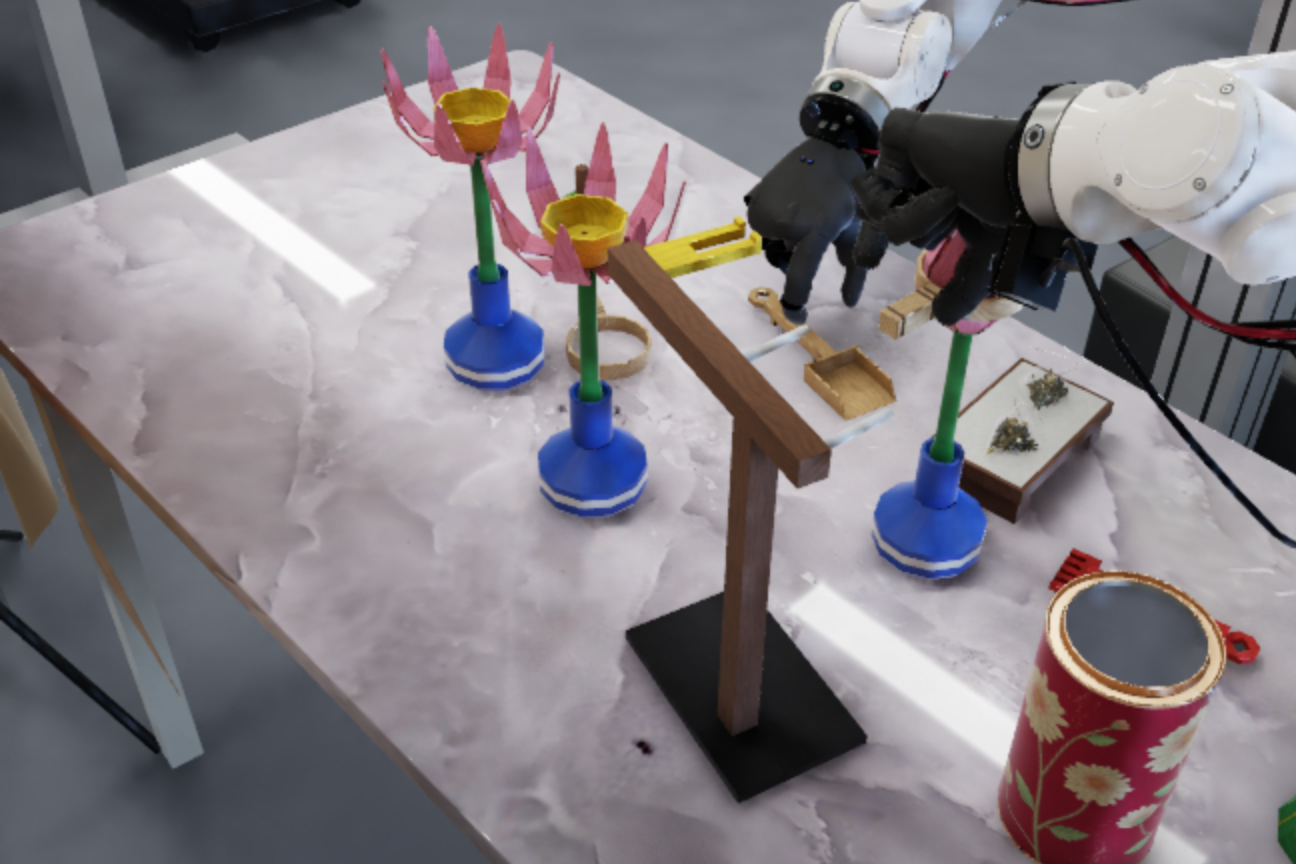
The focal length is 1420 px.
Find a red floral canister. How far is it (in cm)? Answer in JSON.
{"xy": [1115, 771], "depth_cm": 81.2}
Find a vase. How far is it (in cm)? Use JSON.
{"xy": [507, 337], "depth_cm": 119.9}
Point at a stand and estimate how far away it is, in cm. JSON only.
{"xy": [701, 653], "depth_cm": 99.6}
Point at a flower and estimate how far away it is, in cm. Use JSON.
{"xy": [585, 249], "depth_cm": 95.4}
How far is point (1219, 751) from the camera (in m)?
0.967
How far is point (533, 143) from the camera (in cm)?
99.1
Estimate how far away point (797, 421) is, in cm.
75.4
